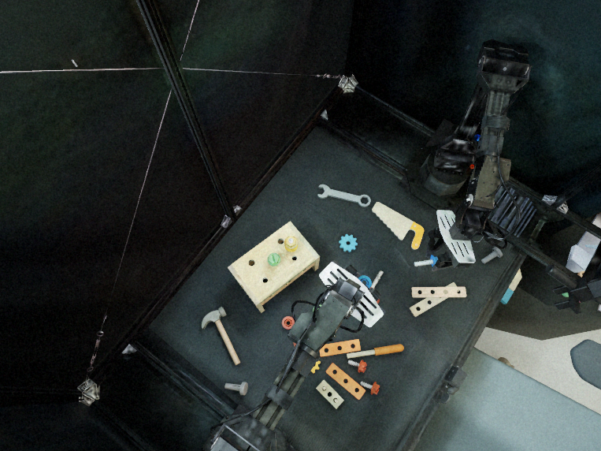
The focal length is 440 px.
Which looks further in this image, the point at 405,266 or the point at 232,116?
the point at 405,266

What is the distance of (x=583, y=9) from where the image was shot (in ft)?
2.797

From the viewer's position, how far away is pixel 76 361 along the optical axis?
1013 mm

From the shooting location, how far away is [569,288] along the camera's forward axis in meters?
1.069

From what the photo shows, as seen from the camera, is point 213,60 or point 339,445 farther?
point 339,445

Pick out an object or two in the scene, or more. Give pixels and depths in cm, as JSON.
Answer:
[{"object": "grey toy wrench", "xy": [350, 198], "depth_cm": 131.5}, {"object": "short cream block", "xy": [334, 393], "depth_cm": 111.3}, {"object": "wooden toy workbench", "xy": [259, 295], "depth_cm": 109.5}, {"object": "toy hammer", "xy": [209, 318], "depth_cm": 117.7}, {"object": "cream strip", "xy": [439, 291], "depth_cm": 121.5}]

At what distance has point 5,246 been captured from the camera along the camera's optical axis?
62.5 centimetres

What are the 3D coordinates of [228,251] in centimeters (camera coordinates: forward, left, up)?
(126.8, 21.1, -7.4)

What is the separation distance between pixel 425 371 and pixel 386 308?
0.190 metres

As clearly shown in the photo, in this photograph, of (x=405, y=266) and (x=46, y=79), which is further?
(x=405, y=266)

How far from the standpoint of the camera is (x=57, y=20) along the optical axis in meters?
0.497

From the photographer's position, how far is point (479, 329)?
1.189 m

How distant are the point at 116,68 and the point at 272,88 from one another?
50.1 cm

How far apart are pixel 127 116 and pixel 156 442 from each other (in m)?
0.831

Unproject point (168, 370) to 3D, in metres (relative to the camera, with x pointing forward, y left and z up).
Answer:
(1.136, 0.343, -0.379)

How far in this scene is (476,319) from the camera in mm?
1199

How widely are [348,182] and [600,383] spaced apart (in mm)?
960

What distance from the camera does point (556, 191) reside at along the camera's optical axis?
1.305 metres
